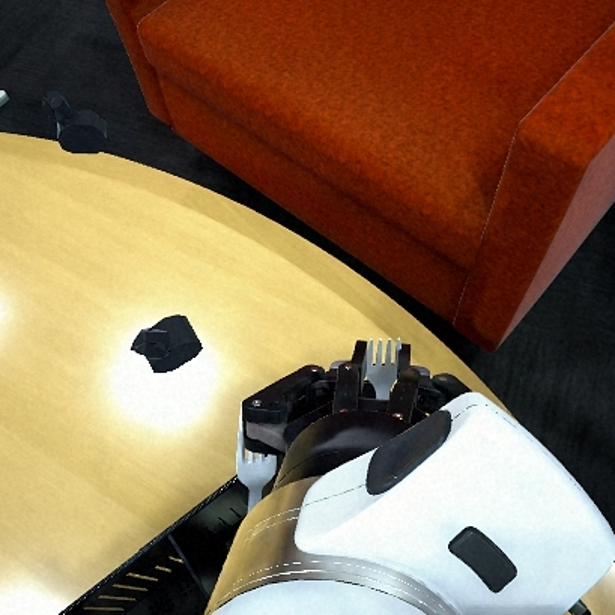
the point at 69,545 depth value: 0.493 meters
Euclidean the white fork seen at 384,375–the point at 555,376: 0.802 meters
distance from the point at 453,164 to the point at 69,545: 0.618 meters
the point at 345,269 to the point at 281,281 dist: 0.063 meters
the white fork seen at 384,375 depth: 0.400 meters
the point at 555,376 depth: 1.089 meters
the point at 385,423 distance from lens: 0.248 meters
